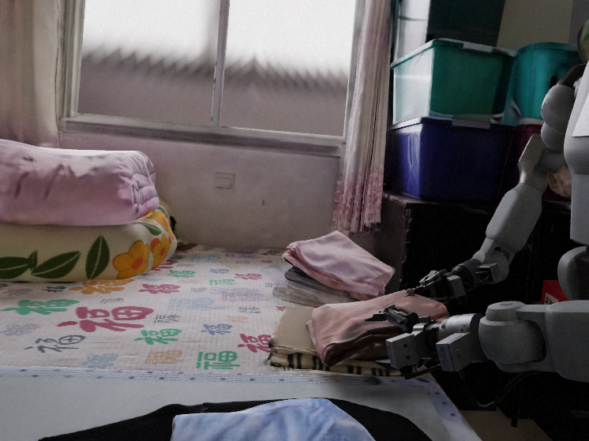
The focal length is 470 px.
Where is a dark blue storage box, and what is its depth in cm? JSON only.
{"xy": [469, 177], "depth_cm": 170.5}
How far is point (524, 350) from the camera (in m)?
0.67
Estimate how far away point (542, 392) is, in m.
1.71
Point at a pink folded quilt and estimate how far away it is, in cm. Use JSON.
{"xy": [4, 180], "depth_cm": 146.5}
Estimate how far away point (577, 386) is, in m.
1.72
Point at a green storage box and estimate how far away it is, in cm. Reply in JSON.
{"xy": [449, 72], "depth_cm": 164.3}
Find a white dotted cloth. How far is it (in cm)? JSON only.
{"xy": [447, 408], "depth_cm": 87.0}
